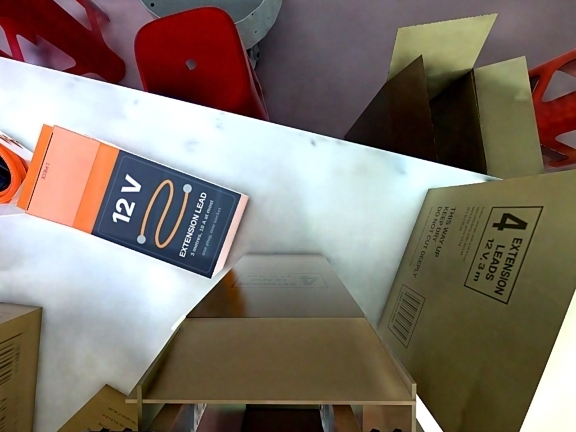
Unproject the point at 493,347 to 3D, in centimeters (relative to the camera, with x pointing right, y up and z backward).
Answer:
(15.5, -10.0, -18.1)

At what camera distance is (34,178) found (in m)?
0.281

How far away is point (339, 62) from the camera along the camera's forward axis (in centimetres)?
114.3

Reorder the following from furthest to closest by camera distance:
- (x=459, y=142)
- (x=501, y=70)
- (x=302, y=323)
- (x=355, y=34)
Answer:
(x=355, y=34), (x=459, y=142), (x=501, y=70), (x=302, y=323)

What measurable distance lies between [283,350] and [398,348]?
0.763 ft

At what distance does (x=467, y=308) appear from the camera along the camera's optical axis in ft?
0.701

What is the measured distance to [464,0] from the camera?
1.129m

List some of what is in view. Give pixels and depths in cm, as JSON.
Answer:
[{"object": "red plastic stool", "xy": [39, 14], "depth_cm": 79.8}]

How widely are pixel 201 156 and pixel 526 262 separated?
360 mm

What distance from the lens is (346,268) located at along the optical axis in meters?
0.343

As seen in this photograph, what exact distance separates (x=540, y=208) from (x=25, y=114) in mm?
601

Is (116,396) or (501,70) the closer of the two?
(116,396)

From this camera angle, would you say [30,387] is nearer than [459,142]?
Yes

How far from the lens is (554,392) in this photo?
0.479 feet

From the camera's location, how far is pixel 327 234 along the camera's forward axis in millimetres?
342

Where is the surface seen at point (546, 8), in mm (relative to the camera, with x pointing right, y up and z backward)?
(1219, 980, -1127)

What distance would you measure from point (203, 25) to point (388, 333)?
0.855 meters

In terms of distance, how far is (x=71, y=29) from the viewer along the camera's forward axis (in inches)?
35.09
